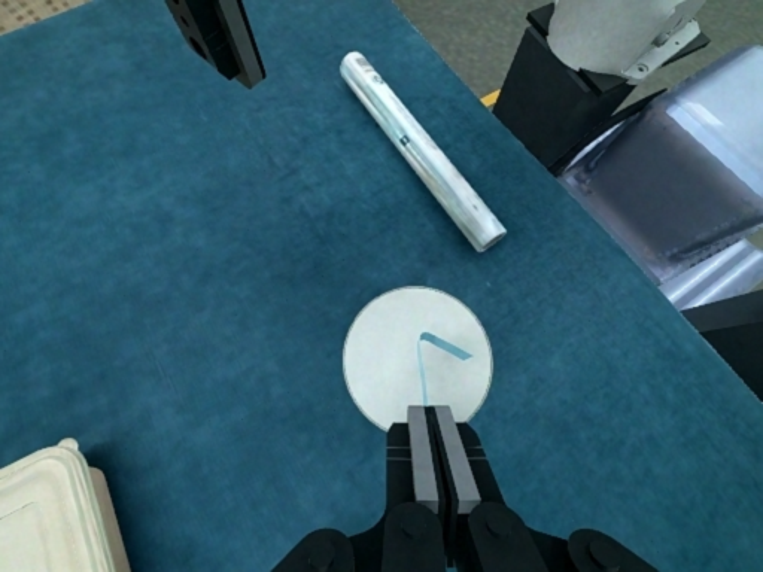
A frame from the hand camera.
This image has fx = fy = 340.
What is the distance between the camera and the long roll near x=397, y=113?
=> 40 cm
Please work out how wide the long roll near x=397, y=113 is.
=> 4 cm
